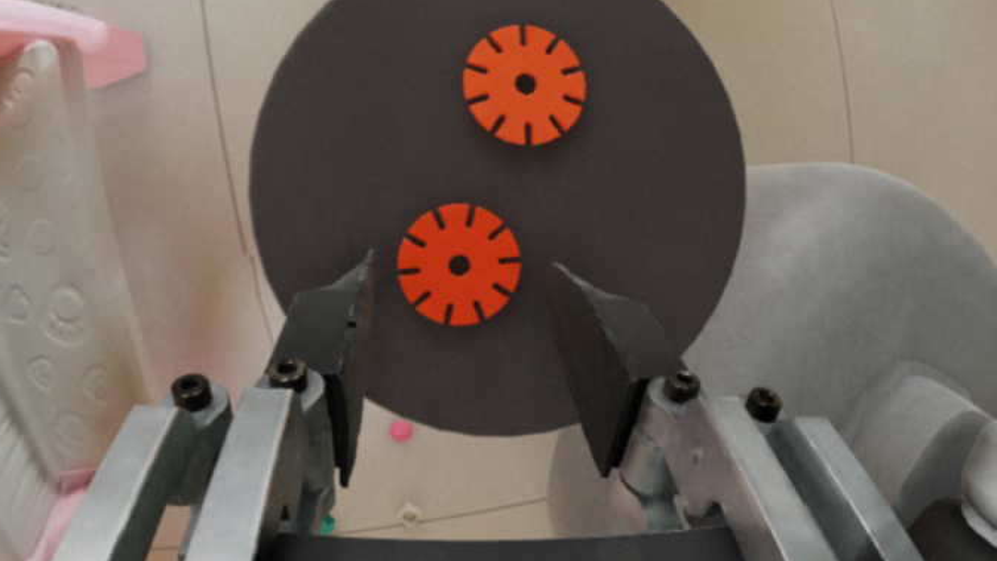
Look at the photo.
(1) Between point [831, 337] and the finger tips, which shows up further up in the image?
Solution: the finger tips
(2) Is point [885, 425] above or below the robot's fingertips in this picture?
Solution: below
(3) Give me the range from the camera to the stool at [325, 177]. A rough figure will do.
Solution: 14 cm
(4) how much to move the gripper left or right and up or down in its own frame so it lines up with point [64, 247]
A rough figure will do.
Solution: 29 cm left, 6 cm down
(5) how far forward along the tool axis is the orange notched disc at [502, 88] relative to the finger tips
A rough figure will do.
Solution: 2 cm
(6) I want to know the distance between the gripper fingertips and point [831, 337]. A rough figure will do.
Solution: 32 cm
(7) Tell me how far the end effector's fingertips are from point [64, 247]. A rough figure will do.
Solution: 37 cm
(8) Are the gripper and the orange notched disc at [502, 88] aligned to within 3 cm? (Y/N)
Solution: N
